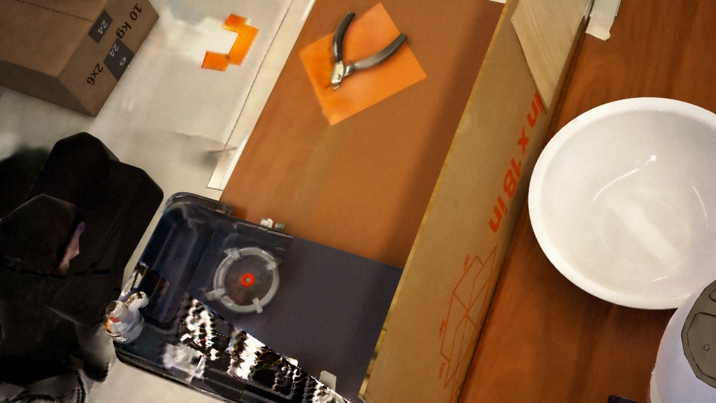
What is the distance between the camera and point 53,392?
1769 millimetres

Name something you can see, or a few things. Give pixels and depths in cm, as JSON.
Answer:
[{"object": "brown cardboard", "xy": [515, 75], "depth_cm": 83.1}, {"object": "side cutters", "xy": [389, 49], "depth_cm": 111.6}]

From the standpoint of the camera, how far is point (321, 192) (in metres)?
1.058

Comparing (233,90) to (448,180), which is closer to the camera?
(448,180)

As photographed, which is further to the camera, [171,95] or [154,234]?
[171,95]

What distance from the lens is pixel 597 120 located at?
0.819 meters

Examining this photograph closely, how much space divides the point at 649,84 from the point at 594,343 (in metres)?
0.286

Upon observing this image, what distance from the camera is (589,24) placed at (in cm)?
94.8

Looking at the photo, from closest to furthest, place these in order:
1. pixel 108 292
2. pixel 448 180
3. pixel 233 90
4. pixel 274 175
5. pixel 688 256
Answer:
pixel 448 180
pixel 688 256
pixel 274 175
pixel 108 292
pixel 233 90

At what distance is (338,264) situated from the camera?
96.9 cm

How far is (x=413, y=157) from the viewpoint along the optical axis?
105.0cm

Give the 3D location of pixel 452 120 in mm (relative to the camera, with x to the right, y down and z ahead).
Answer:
(115, -99, 1060)

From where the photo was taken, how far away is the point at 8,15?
2.033 meters

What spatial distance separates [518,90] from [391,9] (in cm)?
36.6

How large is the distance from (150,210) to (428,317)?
48.84 inches

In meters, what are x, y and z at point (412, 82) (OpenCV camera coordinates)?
(0.069, -0.151, 1.097)

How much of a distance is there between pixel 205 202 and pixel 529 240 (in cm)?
42.8

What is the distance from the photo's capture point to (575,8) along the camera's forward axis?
93.5cm
